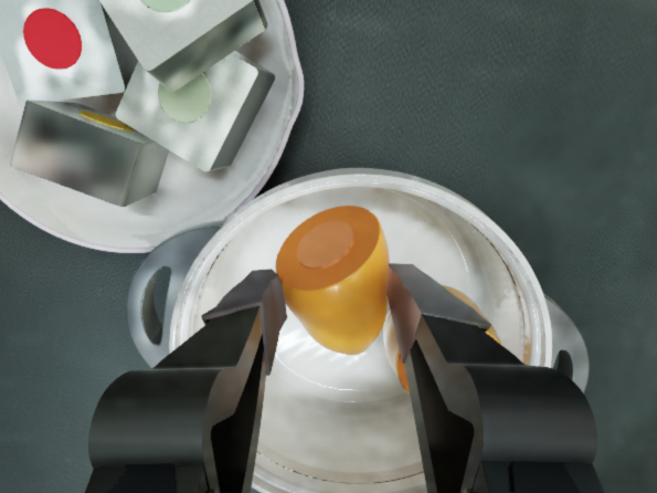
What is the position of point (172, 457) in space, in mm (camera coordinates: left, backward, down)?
(27, -96, 37)

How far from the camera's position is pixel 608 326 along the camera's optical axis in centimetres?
22.4

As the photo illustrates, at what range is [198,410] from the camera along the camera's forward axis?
0.315 ft

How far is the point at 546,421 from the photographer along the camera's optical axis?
0.314 ft

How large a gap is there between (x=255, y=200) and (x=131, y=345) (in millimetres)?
112

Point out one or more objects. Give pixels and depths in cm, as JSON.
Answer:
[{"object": "white toy block", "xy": [194, 133], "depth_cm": 17.7}]

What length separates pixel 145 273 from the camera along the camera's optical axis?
17.1 cm

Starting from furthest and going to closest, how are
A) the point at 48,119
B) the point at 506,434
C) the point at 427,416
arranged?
the point at 48,119 → the point at 427,416 → the point at 506,434

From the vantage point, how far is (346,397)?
0.233 metres

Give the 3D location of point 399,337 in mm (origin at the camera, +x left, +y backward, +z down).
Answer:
(-20, -156, 26)

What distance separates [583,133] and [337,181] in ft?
0.350

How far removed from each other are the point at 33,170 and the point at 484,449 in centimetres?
15.1

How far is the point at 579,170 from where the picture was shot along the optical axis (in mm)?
206

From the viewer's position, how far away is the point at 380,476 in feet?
0.643

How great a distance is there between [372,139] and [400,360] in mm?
82

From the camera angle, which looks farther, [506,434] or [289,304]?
[289,304]

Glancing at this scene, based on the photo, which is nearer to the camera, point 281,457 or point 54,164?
point 54,164

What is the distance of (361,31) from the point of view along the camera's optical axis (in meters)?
0.193
